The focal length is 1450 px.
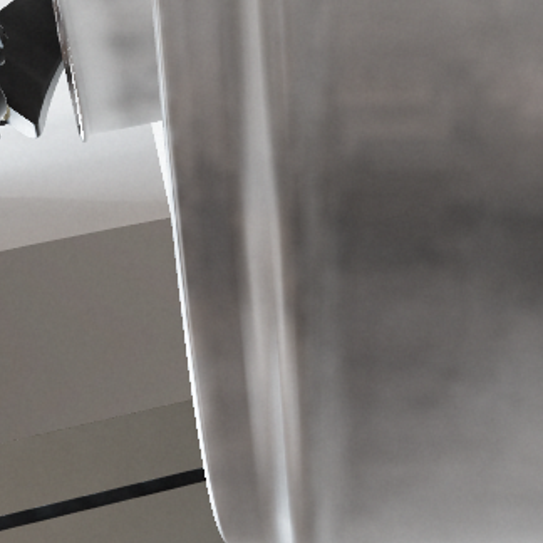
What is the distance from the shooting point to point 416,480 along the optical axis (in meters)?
0.152

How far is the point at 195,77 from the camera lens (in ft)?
0.400

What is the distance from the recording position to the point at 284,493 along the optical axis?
15.5 cm

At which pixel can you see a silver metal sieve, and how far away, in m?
[466, 98], 0.120 m

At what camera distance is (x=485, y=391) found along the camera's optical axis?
139mm

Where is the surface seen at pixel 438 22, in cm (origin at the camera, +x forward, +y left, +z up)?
(11.7, -1.4, 2.0)

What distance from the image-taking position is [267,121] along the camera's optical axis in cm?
12.1

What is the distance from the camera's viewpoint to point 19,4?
611mm

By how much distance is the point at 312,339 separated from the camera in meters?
0.133

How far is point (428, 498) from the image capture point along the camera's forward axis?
0.511 feet
